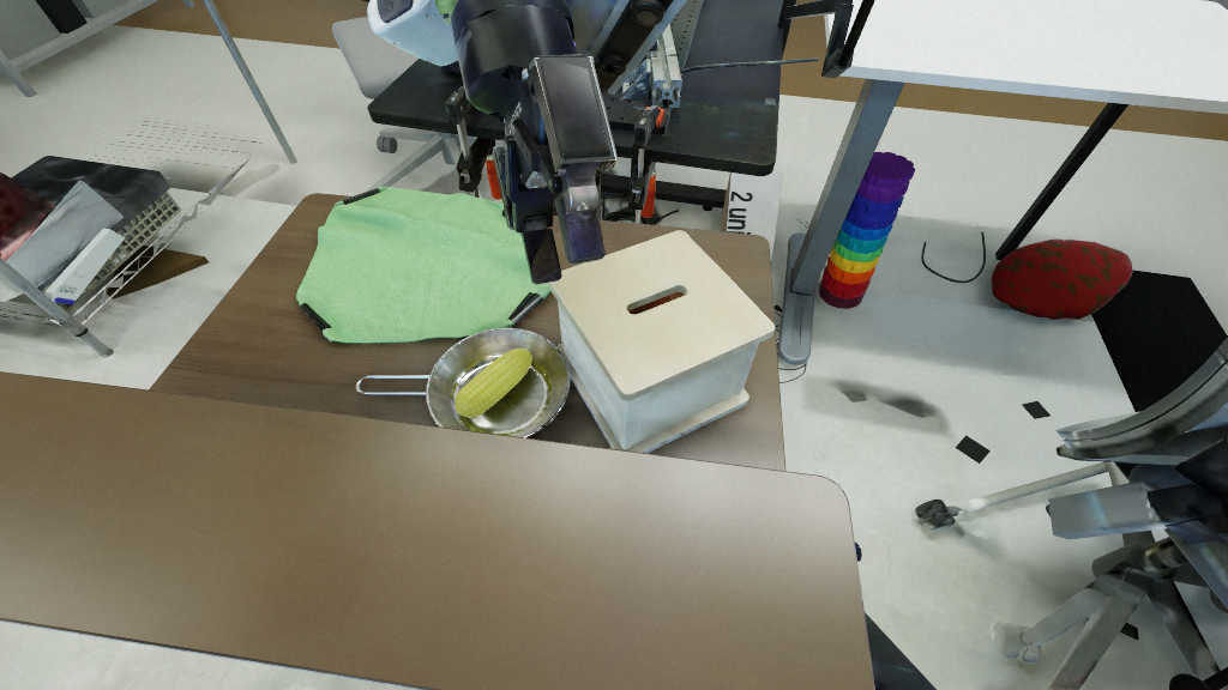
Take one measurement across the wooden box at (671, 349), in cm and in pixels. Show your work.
Physical size ≈ 18.5 cm
Edges: (622, 249), (707, 423)
Size in the image = √((707 - 622)² + (423 - 249)²) = 194 px
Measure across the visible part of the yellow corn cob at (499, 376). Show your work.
Physical size ≈ 9.1 cm
Edges: (458, 413), (529, 352)
Size in the image = √((529 - 458)² + (413 - 352)²) = 94 px
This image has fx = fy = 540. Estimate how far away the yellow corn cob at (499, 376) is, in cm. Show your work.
Depth = focal length × physical size / size in the image = 540 × 9.1 / 94 = 52.3 cm
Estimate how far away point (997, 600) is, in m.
1.07
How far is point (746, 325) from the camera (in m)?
0.45
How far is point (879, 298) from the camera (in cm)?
158.1
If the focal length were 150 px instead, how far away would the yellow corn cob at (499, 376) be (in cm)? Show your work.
Depth = focal length × physical size / size in the image = 150 × 9.1 / 94 = 14.5 cm
